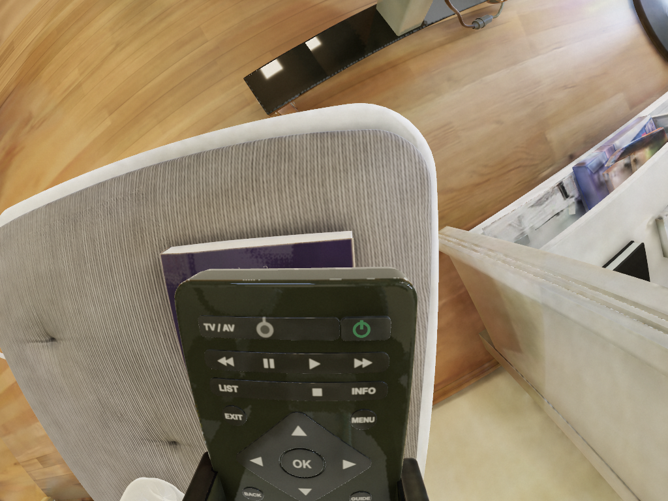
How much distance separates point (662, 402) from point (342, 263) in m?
0.242

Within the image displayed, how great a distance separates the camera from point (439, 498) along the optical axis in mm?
455

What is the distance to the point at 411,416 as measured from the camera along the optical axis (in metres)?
0.214

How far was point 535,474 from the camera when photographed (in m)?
0.389

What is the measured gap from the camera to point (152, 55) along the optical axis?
2.041ft

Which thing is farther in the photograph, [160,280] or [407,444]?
[407,444]

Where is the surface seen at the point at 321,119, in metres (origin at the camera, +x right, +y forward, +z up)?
(-0.008, 0.204, 0.084)

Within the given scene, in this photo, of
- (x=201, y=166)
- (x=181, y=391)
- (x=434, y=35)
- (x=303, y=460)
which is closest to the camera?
(x=303, y=460)

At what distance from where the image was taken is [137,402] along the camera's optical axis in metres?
0.211

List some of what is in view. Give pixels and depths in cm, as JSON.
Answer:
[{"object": "remote control", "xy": [323, 355], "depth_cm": 7.0}]

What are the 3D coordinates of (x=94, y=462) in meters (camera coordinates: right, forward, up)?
(-0.240, 0.226, -0.212)

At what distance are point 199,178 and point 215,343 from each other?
0.471 feet

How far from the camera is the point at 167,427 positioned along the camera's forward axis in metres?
0.216

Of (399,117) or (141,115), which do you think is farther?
(141,115)

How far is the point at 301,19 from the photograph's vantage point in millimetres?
613

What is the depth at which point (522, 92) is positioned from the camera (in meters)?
0.630

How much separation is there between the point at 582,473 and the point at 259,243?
1.864ft
